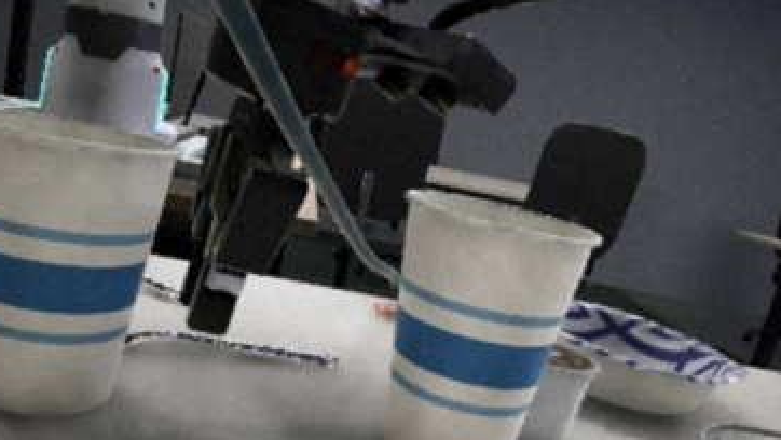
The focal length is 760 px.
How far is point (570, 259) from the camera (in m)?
0.310
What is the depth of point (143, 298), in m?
0.492
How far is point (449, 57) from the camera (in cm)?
36.4
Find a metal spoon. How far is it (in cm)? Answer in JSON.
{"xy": [326, 363], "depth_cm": 43.8}
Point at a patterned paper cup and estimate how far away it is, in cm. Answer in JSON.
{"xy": [475, 367], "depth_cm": 31.7}
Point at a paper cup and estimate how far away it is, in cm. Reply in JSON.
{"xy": [26, 193], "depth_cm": 28.3}
